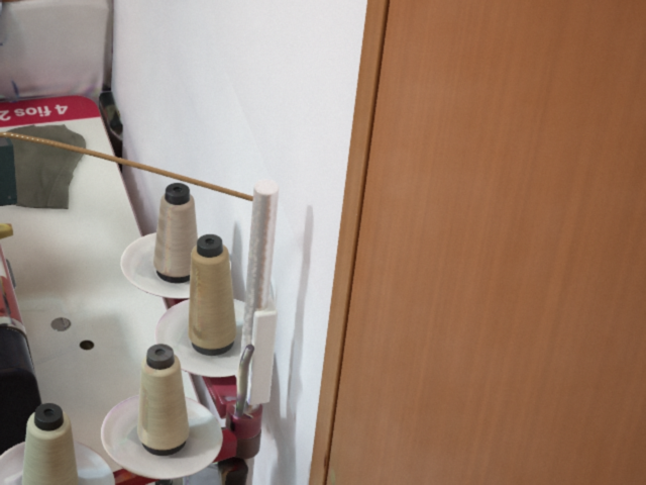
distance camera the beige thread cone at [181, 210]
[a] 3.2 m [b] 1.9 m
b
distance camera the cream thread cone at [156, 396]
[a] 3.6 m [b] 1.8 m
b
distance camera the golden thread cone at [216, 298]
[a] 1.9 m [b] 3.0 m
a
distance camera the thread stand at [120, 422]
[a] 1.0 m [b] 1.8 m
b
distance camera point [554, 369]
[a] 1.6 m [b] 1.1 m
b
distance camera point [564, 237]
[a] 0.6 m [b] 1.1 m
b
